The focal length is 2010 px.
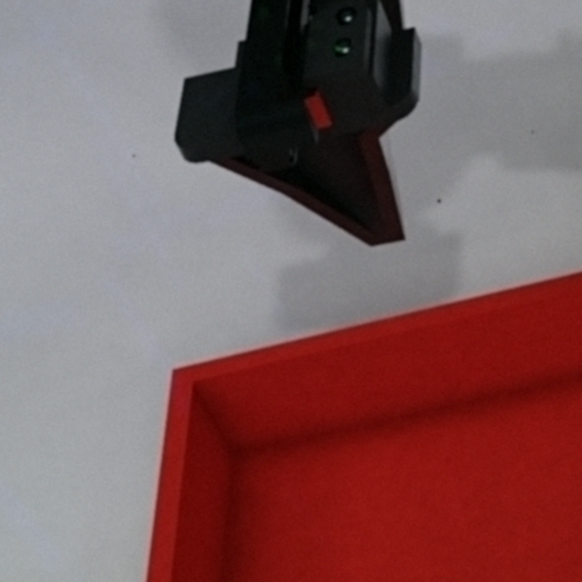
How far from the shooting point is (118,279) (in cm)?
74.0

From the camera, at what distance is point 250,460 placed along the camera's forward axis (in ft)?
2.106

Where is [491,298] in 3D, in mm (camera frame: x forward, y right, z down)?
(601, 60, 2)

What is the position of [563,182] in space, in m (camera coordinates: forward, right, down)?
(0.687, 0.093, -0.037)

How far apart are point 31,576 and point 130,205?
0.176 m

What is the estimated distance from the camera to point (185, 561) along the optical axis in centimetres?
58.3

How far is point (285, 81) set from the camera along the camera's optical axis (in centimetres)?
46.4

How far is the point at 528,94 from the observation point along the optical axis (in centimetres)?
72.8

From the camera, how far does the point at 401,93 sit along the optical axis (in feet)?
1.554

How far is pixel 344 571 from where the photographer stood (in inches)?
23.42

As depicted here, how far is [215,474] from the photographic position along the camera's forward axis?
0.624 m

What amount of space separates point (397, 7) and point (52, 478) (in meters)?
0.209

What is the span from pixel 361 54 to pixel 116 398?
0.257m

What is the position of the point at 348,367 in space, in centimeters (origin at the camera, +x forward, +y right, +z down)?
(61.7, 1.8, 2.3)

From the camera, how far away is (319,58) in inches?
18.53
